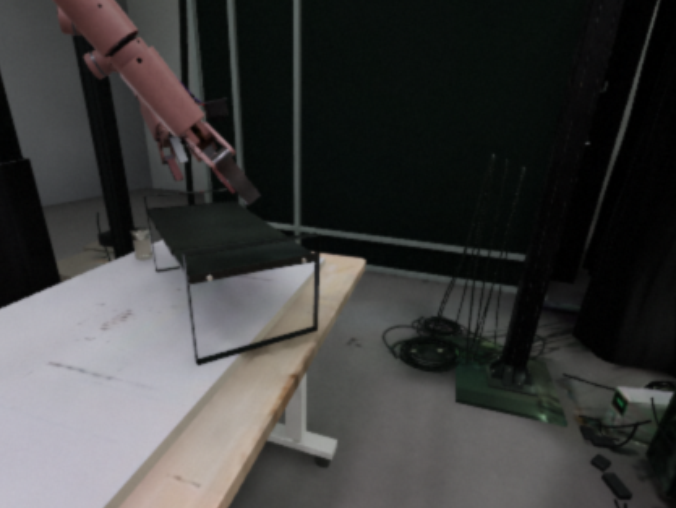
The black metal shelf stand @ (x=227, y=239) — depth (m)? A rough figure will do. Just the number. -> 0.7
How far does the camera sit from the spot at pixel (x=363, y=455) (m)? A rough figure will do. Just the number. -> 1.2
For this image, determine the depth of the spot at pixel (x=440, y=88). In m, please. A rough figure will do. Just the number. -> 2.2
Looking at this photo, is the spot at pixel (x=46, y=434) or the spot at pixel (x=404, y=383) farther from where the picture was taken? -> spot at pixel (x=404, y=383)
